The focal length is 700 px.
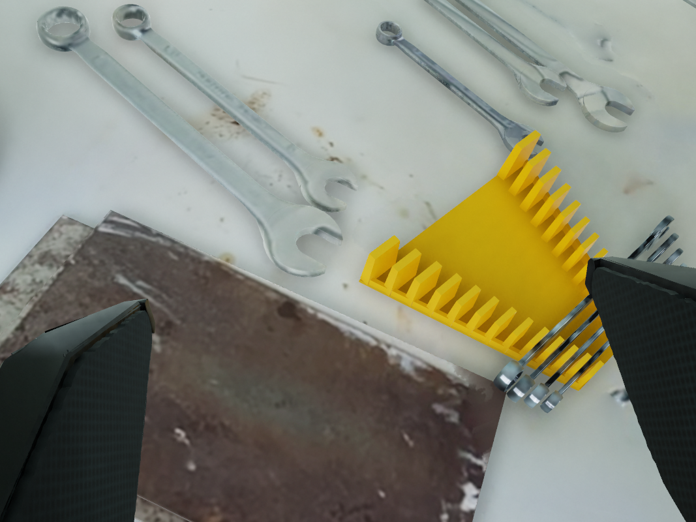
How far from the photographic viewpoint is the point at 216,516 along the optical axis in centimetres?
25.1

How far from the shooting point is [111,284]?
11.48 inches

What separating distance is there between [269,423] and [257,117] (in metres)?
0.16

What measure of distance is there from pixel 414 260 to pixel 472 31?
0.17m

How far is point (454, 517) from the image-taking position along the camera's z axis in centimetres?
26.4

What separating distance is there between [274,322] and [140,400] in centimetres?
19.8

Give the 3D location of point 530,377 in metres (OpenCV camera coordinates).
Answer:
(0.075, 0.048, 0.289)

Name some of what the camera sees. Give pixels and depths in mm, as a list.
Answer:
- silver wrench (512, 128): 370 mm
- yellow wrench organizer (516, 232): 341 mm

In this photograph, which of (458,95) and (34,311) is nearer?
(34,311)

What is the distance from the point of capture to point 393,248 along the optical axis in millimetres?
303

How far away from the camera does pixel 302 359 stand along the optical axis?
287mm

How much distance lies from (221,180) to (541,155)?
0.503 ft

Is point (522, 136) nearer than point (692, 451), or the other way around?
point (692, 451)

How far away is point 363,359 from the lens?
0.29 metres

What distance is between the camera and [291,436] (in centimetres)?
27.0

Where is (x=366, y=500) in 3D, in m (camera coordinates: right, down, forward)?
(0.007, 0.089, 0.262)

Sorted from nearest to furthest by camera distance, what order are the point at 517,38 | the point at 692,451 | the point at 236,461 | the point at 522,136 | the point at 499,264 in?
the point at 692,451 → the point at 236,461 → the point at 499,264 → the point at 522,136 → the point at 517,38

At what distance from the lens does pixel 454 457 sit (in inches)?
10.84
